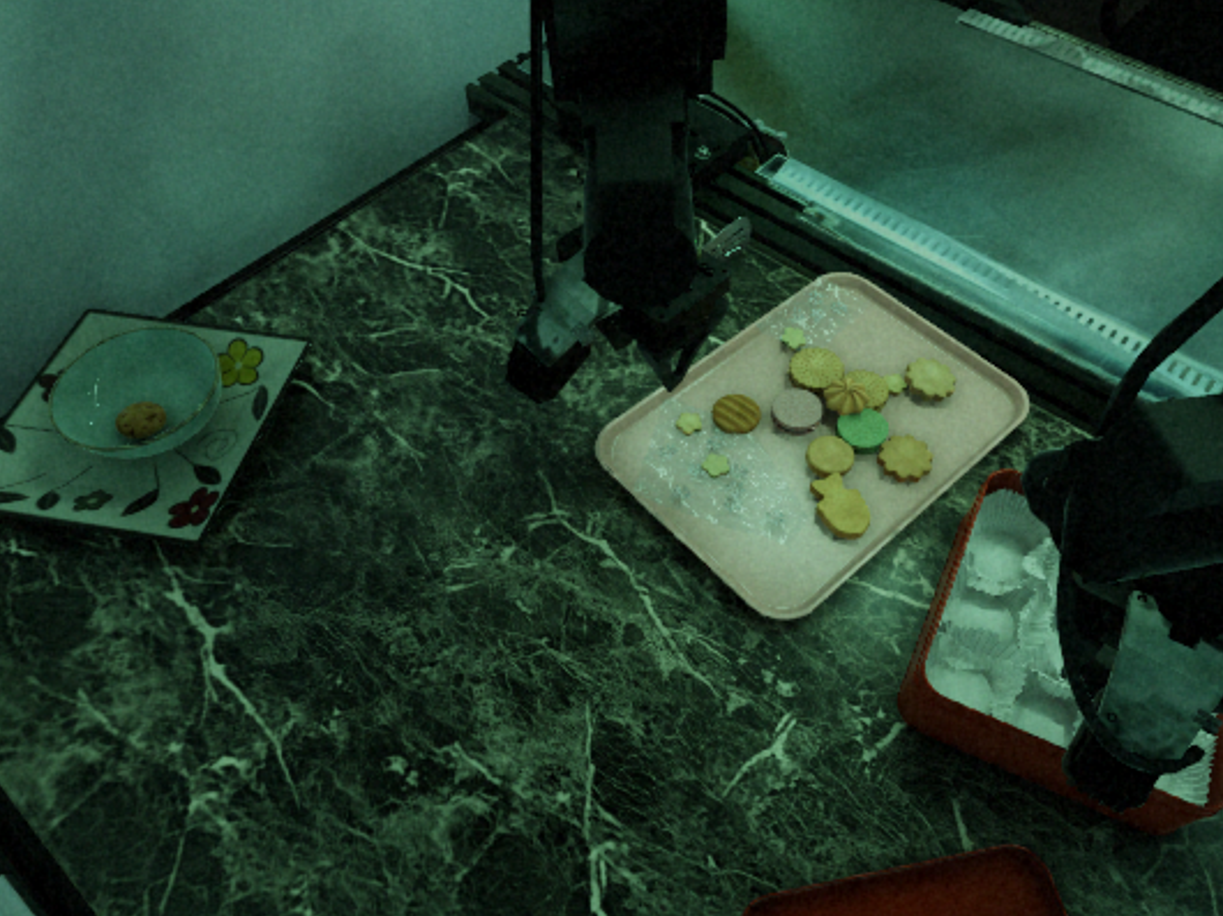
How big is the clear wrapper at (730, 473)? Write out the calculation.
Real span ≈ 12.3 cm
Edge pixels: (649, 445), (795, 496)
Span in the image = √((795 − 649)² + (496 − 445)²) = 155 px
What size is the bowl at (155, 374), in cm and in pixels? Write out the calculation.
Real span ≈ 12.7 cm
Edge pixels: (48, 405), (221, 381)
Span in the image = √((221 − 48)² + (405 − 381)²) = 175 px
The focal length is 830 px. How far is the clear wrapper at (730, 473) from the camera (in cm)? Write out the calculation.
Distance from the camera = focal length × real span ÷ span in the image = 830 × 12.3 ÷ 155 = 65.9 cm
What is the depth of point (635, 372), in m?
0.699
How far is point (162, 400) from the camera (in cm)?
66.7
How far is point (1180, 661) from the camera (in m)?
0.370
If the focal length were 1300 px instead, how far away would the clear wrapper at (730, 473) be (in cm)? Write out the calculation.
Distance from the camera = focal length × real span ÷ span in the image = 1300 × 12.3 ÷ 155 = 103.2 cm
